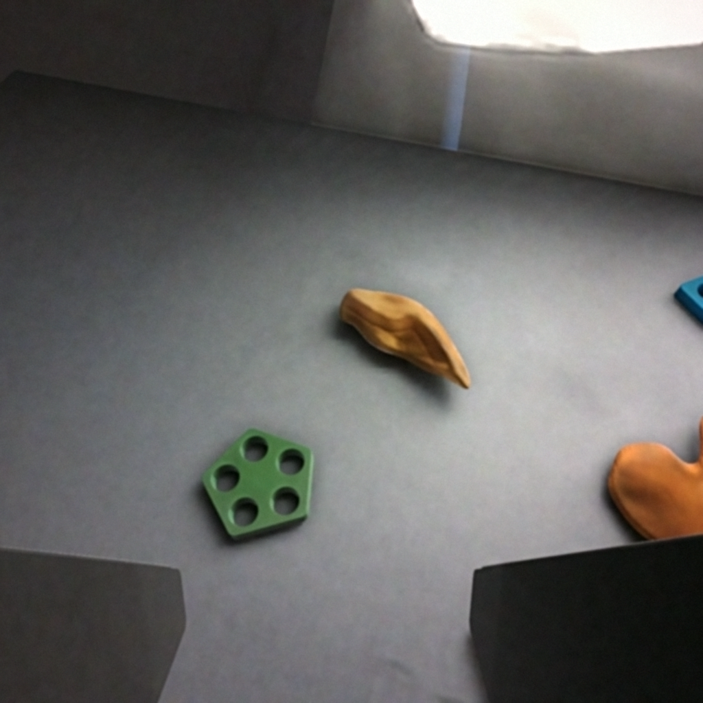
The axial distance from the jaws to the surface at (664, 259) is 247 mm.
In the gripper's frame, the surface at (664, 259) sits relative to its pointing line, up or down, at 20 mm up.
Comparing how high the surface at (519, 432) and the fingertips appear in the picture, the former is higher.
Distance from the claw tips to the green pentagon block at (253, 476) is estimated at 161 mm.
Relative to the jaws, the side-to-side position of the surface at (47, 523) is 135 mm left.
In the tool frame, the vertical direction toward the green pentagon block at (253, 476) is down.
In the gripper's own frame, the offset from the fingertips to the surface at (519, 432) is 87 mm right, 53 mm down and 164 mm forward.
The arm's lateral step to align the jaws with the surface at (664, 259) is 192 mm right.
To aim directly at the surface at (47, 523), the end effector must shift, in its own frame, down.
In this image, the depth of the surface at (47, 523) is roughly 240 mm.
